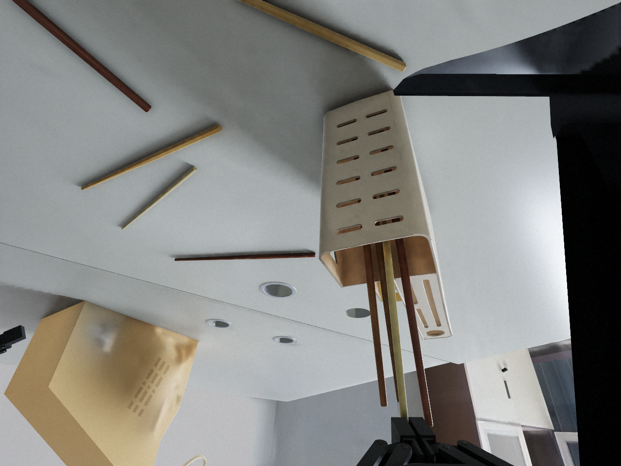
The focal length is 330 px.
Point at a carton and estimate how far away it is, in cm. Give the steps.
Location: (124, 407)
Edges: (19, 363), (173, 417)
Size in pixels = √((173 - 19)² + (417 - 363)²) = 163 px
Real size ≈ 39.4 cm
Depth = focal length · real size / size in pixels = 330 · 39.4 / 163 = 79.8 cm
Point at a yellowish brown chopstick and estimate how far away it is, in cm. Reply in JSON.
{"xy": [323, 32], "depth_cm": 25.6}
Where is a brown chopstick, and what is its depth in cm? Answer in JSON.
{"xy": [424, 394], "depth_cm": 20.4}
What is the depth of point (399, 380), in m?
0.190
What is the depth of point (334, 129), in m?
0.293
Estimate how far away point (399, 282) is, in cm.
25.4
